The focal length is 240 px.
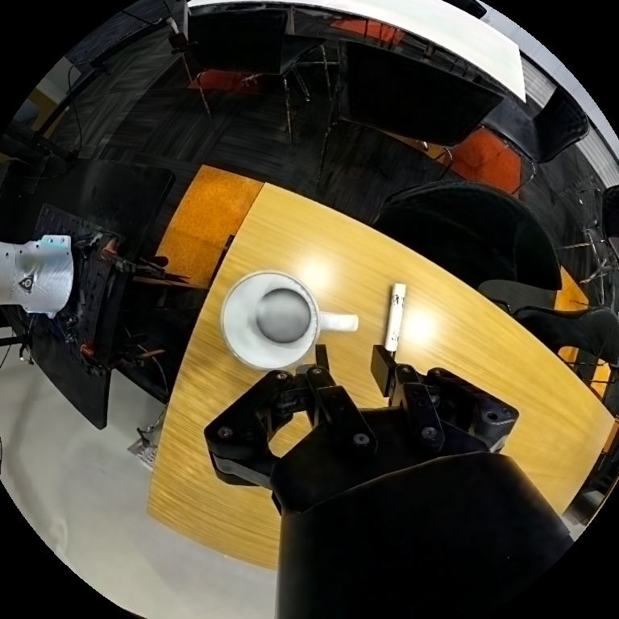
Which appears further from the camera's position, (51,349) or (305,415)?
(51,349)

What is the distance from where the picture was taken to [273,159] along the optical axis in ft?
3.60

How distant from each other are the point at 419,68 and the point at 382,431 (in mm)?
650

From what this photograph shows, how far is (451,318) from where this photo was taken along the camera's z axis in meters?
0.33

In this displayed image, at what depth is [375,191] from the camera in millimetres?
1100

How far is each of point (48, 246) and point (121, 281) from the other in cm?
19.1

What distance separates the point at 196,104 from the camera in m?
1.09

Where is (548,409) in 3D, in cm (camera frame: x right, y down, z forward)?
(55.5, 23.1, 33.4)

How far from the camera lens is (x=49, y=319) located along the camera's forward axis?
0.35 m

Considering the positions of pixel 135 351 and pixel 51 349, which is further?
pixel 135 351

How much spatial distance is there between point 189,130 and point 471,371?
1752mm

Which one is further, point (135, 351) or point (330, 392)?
point (135, 351)

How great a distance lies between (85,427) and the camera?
564 millimetres

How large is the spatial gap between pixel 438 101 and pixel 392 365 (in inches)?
27.20

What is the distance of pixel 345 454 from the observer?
0.07 metres

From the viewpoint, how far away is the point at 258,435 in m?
0.08

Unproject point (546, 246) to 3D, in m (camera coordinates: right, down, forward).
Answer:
(0.482, -0.129, 0.314)
